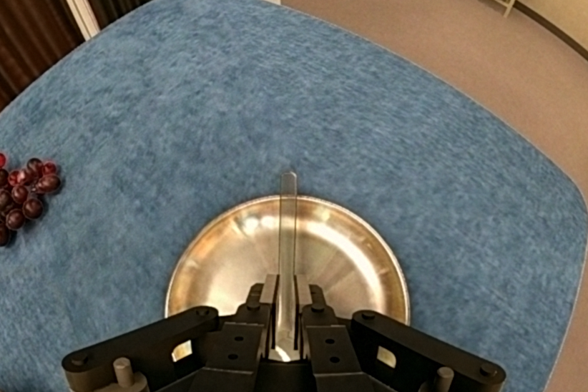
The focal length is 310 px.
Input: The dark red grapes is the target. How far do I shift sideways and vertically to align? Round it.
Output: In the wrist camera view, aligning the jaws with the dark red grapes takes a move of 23 centimetres left and 4 centimetres up.
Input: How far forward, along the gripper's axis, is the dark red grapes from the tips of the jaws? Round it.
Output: The axial distance from the jaws to the dark red grapes is 3 centimetres.
